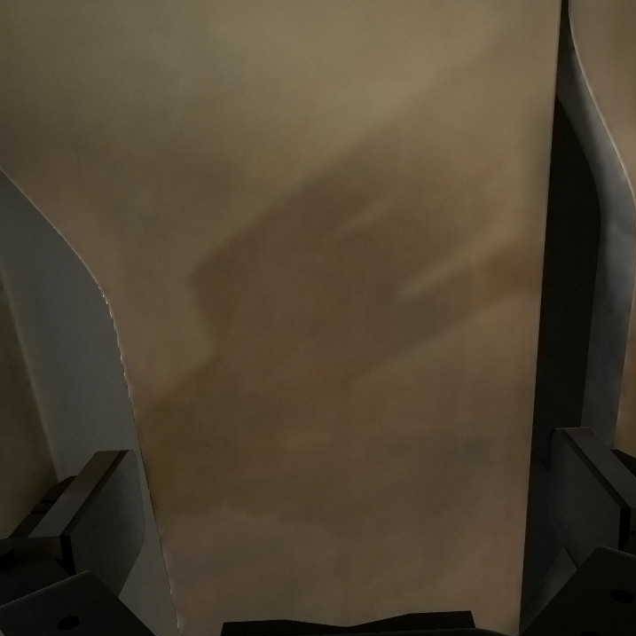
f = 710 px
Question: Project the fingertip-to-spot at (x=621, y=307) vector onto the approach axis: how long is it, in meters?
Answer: About 0.008 meters, forward only.

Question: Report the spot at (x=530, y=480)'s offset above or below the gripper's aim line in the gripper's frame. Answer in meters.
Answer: You'd move 0.103 meters down.

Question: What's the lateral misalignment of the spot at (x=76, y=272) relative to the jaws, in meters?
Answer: I'd say 0.068 meters to the left.

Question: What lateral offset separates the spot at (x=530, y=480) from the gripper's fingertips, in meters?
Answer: Estimate: 0.103 meters to the right.

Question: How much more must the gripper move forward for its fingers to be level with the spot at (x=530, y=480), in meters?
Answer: Approximately 0.207 meters.

